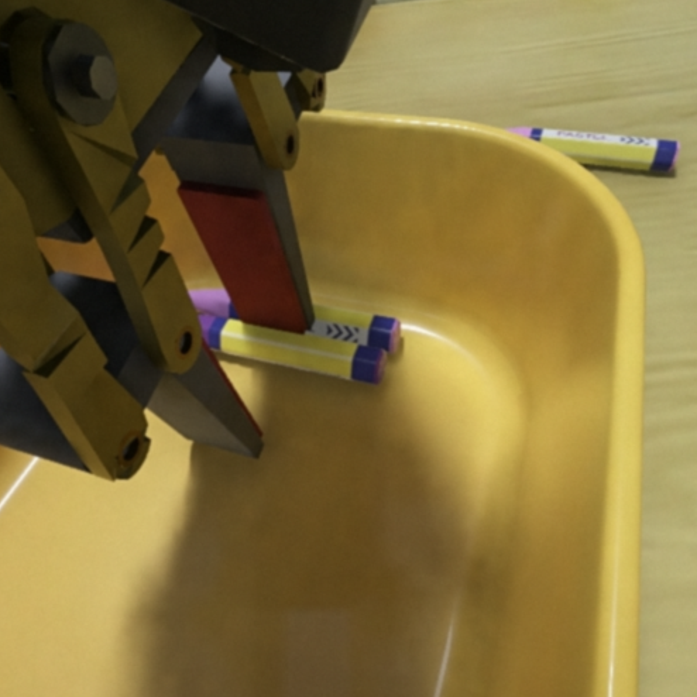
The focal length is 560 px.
Report the depth value at the point at 301,464. Report lengths in inches. Answer in a sentence.
Answer:
The z-distance from the camera to the point at 301,464 is 6.1 in.
How far is the point at 98,378 away from the point at 196,267? Report lengths in inches. Answer in a sentence.
Answer:
From the point at 98,378 to the point at 196,267 it is 4.9 in.
please estimate depth for the point at 196,267
Report lengths in inches. Answer in a sentence.
Answer:
Relative to the camera, the point at 196,267 sits at a depth of 7.8 in.
the depth at the point at 37,666? Report lengths in inches. Answer in a sentence.
Answer:
In this image, the depth of the point at 37,666 is roughly 5.0 in.
